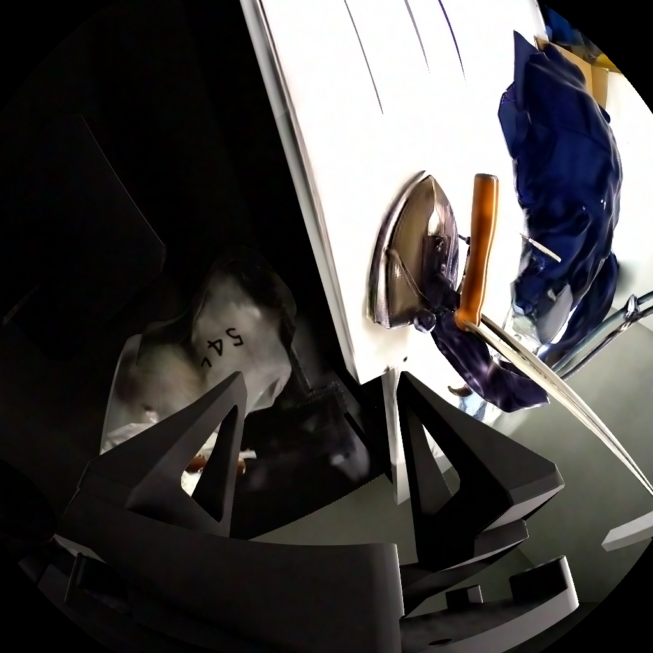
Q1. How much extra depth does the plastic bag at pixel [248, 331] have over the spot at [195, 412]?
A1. 79.5 centimeters.

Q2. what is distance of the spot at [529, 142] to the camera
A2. 31.4 centimeters.

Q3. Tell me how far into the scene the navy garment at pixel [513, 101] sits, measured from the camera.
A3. 28.7 centimeters.

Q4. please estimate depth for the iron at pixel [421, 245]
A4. 31.3 centimeters.

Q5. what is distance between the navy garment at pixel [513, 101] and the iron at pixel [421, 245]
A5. 39.8 centimeters.

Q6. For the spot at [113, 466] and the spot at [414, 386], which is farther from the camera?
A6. The spot at [414, 386].

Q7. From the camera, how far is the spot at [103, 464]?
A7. 4.1 centimeters.

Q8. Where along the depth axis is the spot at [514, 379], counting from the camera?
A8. 30.3 centimeters.

